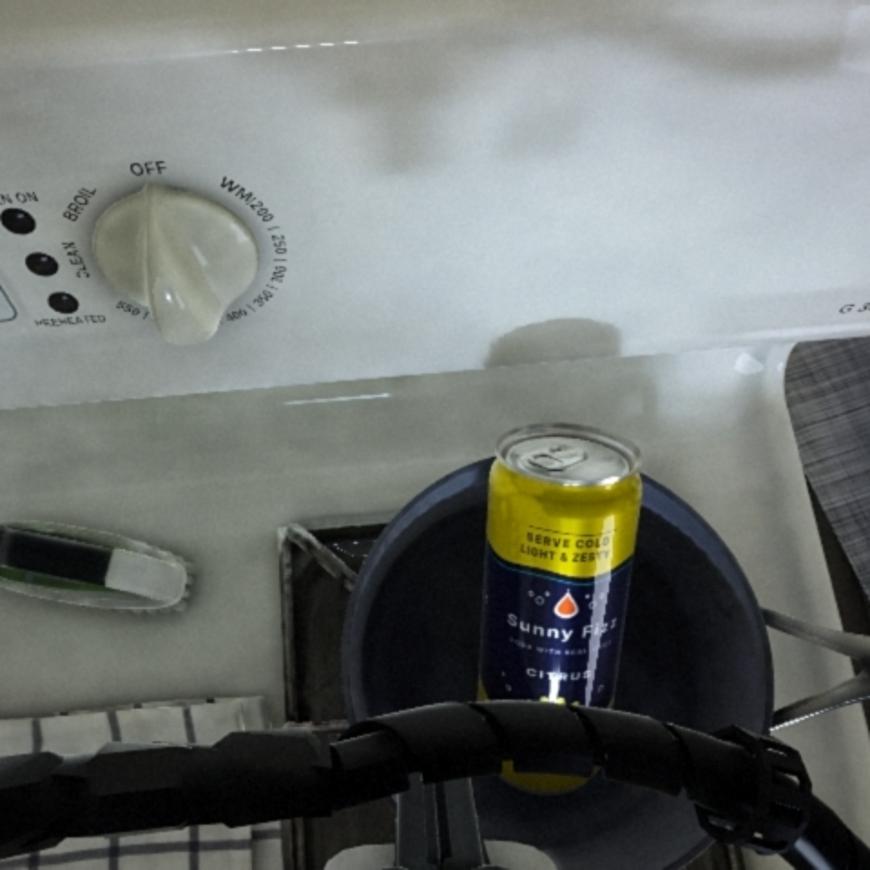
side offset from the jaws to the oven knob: 7.9cm to the left
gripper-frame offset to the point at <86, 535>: 17.0cm to the left, 1.9cm down, 24.8cm forward
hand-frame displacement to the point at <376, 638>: 1.9cm to the left, 6.0cm down, 21.3cm forward
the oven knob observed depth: 23.1cm
